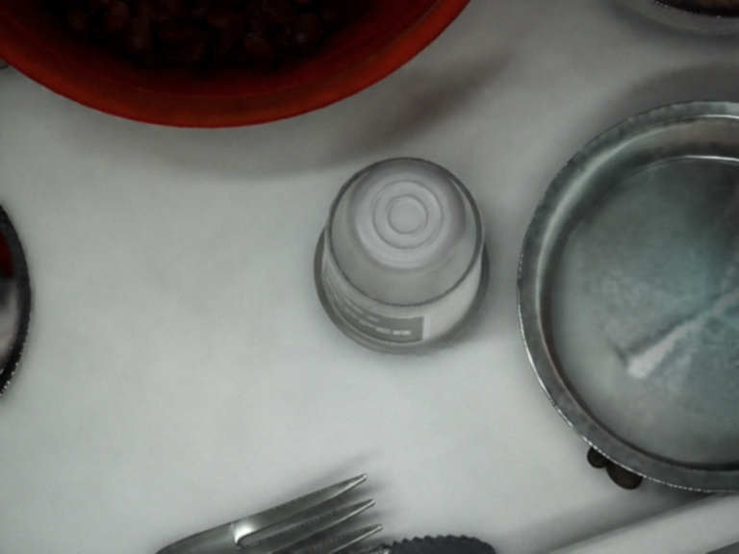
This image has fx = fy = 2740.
Estimate how far point (100, 225) lies from point (566, 145) in the physical scene. Answer in cm. Number only.
13
How far away from the viewer does the fork located at (222, 537) sit in cm? Number only.
71
What is the depth value of the small container located at (393, 269) in cm? Number only.
65
Check whether the distance from the camera to point (226, 163) exceeds 31 centimeters. (Y/N)
Y
Point (59, 392) is how far from the camera in cm? Number only.
72
i need the depth for point (147, 167)
Answer in cm. Number only.
73
